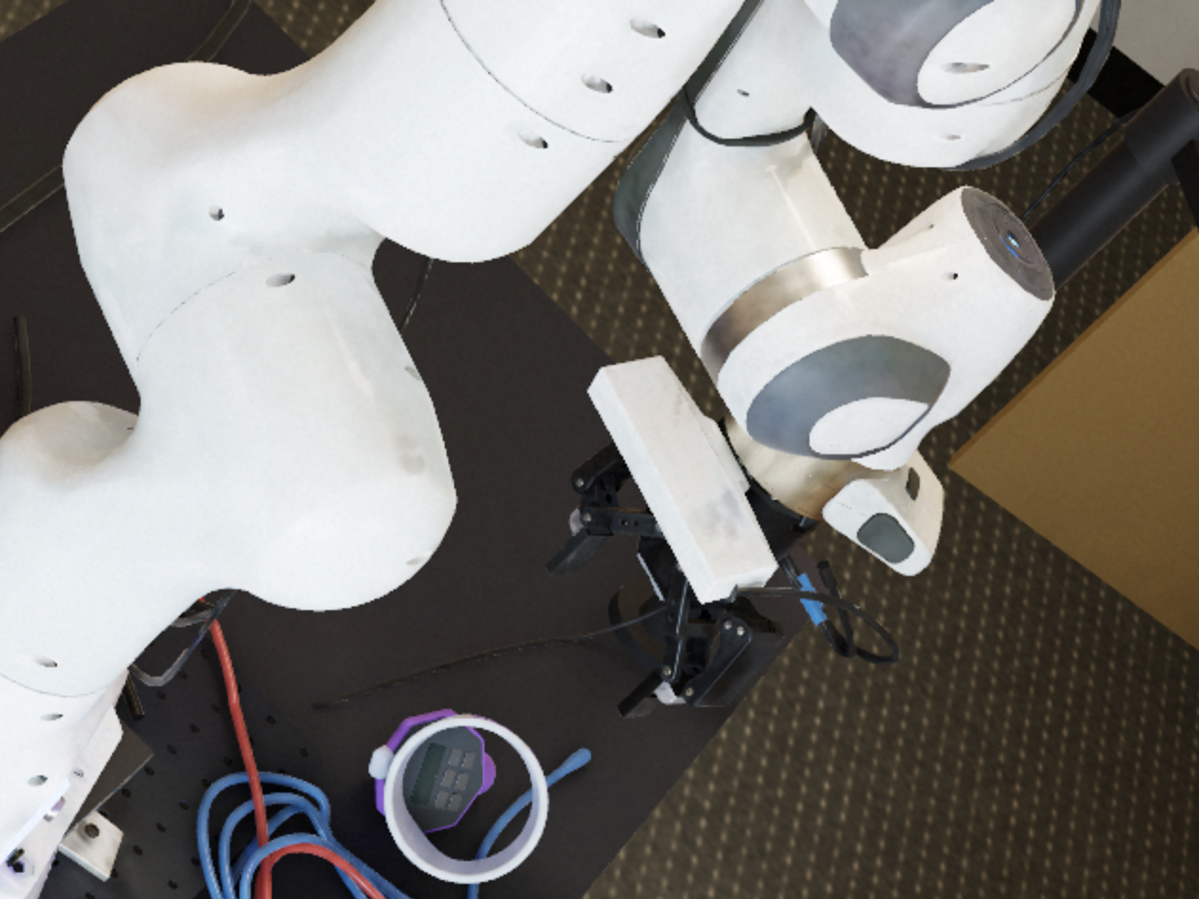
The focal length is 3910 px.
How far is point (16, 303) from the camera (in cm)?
222.6
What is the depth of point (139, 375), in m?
1.634
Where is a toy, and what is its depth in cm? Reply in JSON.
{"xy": [436, 749], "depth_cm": 215.7}
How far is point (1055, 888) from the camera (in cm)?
376.3
